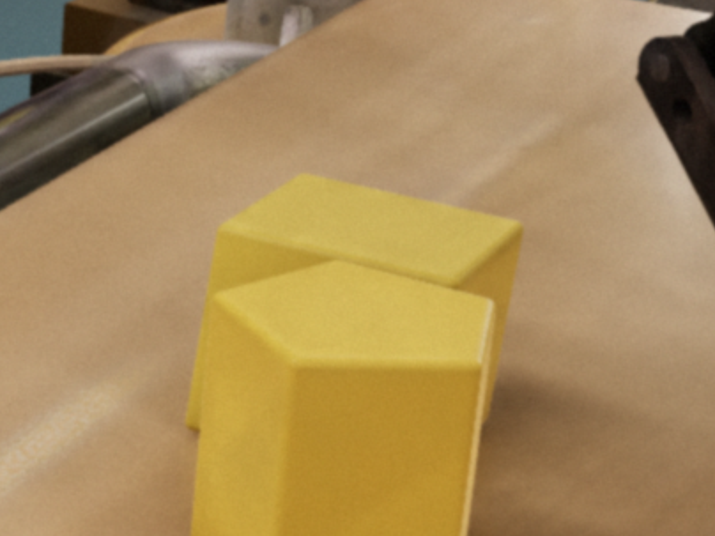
How far off is the yellow block at [351, 425] from whoever took this picture? 13.3 in.
Work out how far pixel [505, 46] is from the camera's viewpoint. 25.5 in.
is pixel [246, 317] more distant from the lens than pixel [574, 268]
Return a boolean. False
